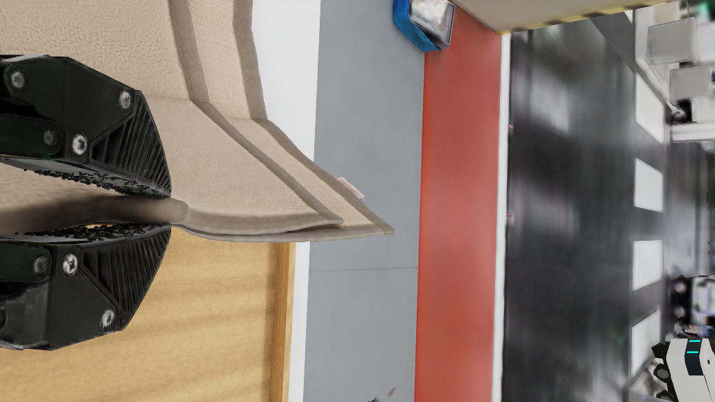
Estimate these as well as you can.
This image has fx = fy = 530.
which of the wooden tray wall near [281, 336] and the blue bin near [405, 21] does the camera see from farther away
blue bin
which of the spot at pixel [299, 239] and the spot at pixel [31, 323] does the camera see from farther away
spot at pixel [299, 239]
which of the spot at pixel [84, 264] and the spot at pixel [260, 366] does the camera see from farther away
spot at pixel [260, 366]
Give an estimate of the distance between the spot at pixel [373, 189] and the blue bin near [405, 21]. Use centimetres. Digits only.
66.7
